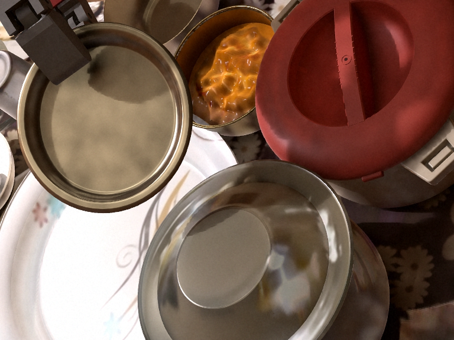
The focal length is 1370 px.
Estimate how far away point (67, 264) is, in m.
1.330
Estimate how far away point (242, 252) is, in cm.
103.7
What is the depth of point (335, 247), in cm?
102.8
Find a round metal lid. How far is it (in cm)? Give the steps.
Pixel: (92, 146)
Edges: (36, 179), (175, 59)
Span in the image = sqrt((175 - 36)^2 + (179 - 59)^2) = 184 px
Actual span ≈ 15.0 cm
Depth = focal length * actual span / span in the image = 1370 * 15.0 / 184 = 111.7 cm
